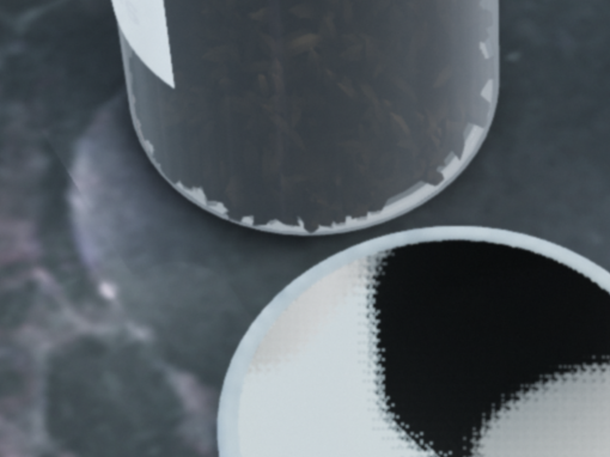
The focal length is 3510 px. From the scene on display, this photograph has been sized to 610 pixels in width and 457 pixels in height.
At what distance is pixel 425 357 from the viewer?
581 mm

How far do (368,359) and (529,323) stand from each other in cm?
2.7

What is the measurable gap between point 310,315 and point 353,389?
0.02 meters

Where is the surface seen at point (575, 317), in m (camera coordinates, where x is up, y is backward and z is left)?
(-0.015, -0.584, -0.045)

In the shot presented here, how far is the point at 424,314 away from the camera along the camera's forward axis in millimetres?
586

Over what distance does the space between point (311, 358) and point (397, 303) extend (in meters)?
0.02

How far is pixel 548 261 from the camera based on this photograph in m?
0.59

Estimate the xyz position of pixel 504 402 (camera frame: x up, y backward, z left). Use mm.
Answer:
(-29, -575, -33)

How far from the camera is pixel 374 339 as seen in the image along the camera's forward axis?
584 millimetres

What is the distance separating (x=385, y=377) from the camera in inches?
22.80

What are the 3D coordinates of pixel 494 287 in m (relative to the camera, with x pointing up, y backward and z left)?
(-0.010, -0.589, -0.032)

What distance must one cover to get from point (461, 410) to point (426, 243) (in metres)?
0.03

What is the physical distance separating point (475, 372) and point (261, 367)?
3.5 centimetres

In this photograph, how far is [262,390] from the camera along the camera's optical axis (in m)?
0.58

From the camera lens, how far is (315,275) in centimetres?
59.2

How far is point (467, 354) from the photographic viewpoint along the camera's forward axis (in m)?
0.58

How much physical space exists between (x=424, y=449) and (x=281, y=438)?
2.3 centimetres

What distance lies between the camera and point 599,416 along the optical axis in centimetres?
57.3
